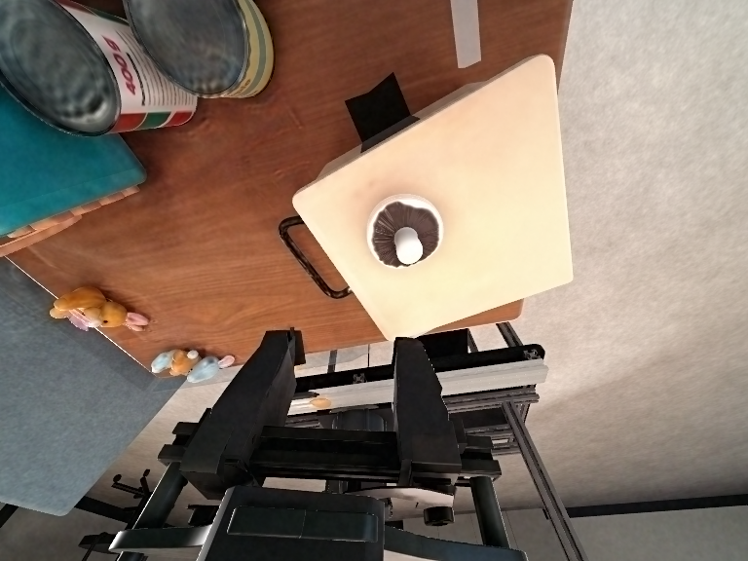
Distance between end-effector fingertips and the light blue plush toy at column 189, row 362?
379 mm
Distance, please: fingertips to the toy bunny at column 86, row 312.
372 mm
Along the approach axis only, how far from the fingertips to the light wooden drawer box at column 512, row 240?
78 mm
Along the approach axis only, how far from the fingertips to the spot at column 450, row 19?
182 mm
